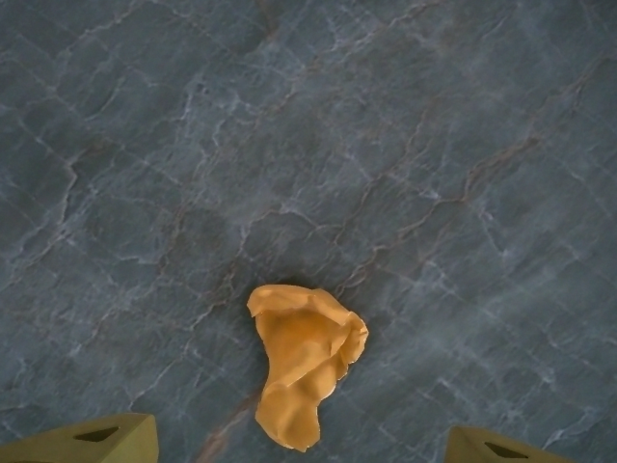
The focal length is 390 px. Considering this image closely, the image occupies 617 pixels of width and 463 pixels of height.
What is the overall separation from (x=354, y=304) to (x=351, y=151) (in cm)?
5.0

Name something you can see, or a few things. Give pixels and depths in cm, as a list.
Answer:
- yellow-orange paper scrap [303,362]: 11.3 cm

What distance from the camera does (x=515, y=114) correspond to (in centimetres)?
12.6

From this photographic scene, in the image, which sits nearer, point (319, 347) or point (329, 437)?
point (319, 347)

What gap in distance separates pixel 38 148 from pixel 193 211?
2.09 inches

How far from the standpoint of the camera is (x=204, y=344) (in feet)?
0.430

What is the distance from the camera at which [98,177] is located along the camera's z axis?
126mm

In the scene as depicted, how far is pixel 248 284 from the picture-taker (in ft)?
0.425

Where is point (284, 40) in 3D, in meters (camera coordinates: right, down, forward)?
(-0.007, -0.060, 0.123)

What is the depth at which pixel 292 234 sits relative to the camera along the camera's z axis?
5.05 inches

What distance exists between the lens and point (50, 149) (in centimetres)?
12.5

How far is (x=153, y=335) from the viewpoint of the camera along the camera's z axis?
0.428 ft

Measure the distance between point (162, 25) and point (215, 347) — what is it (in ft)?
0.345

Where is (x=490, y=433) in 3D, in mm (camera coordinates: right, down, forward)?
(36, 40, 78)

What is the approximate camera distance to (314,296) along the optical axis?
0.108 m

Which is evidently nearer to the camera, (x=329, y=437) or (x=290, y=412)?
(x=290, y=412)
